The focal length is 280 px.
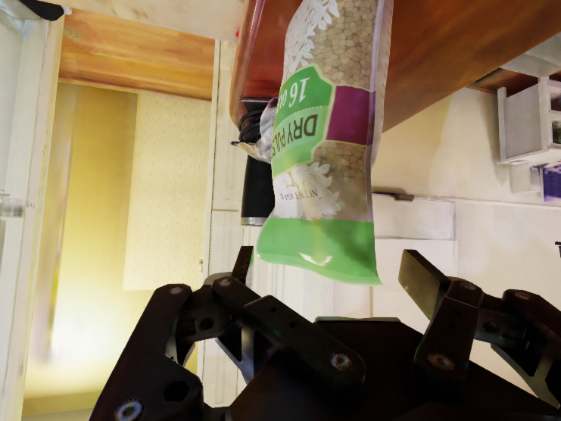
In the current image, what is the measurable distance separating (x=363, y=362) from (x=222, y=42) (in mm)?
1954

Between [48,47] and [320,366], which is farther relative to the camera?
[48,47]

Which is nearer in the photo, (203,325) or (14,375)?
(203,325)

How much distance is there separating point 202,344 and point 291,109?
1.605 m

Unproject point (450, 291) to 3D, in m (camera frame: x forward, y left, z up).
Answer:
(0.110, -0.068, -0.032)

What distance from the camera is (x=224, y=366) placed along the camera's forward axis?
60.10 inches

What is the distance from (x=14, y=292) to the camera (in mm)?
1308

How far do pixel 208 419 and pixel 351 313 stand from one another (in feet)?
6.046

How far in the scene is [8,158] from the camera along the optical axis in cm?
134.5

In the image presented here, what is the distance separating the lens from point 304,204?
0.600 ft

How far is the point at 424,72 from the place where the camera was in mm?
310

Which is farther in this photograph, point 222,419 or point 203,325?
point 203,325

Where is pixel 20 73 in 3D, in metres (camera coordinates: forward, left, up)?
(1.386, 1.291, 0.679)

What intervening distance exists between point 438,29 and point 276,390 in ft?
1.012

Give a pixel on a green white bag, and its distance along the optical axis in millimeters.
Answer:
[332, 238], 155 millimeters

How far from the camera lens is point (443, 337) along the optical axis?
7.9 cm

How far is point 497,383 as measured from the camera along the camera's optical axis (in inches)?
2.89

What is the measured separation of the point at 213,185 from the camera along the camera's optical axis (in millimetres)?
1588
